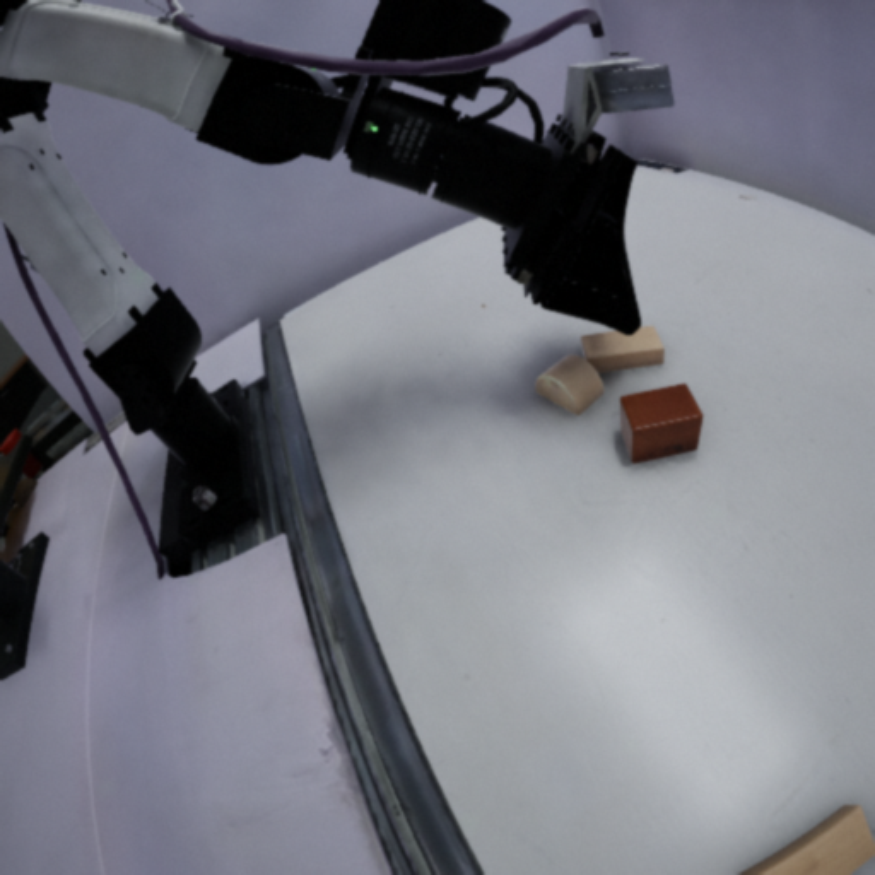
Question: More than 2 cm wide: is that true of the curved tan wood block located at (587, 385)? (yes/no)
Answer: Yes

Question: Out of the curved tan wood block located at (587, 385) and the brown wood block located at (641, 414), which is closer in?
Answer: The brown wood block

